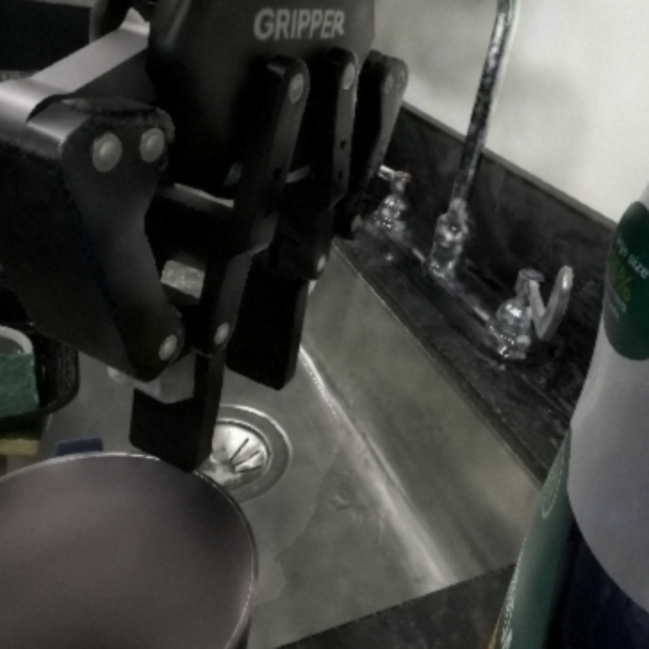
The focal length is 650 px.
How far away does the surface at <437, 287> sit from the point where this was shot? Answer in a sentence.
It's roughly 54 cm from the lens.
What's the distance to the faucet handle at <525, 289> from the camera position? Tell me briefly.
Close to 46 cm.
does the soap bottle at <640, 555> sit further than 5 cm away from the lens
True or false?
true
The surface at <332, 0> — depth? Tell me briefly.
Roughly 14 cm.
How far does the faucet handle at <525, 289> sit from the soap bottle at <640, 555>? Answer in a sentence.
The distance is about 35 cm.
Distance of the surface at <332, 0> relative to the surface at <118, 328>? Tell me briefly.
Somewhere around 9 cm.
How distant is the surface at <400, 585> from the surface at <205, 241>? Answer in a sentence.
The distance is about 41 cm.
